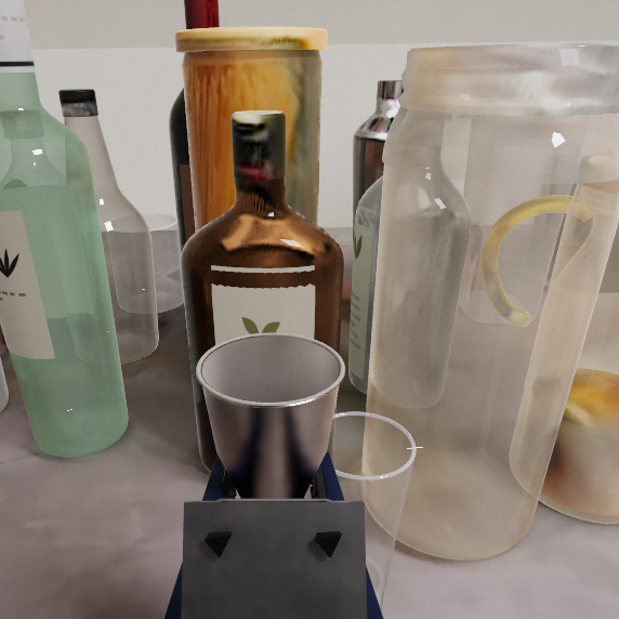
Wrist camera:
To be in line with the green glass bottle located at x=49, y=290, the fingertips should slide 13.6 centimetres left.
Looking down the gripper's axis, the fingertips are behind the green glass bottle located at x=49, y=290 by 15.3 centimetres.
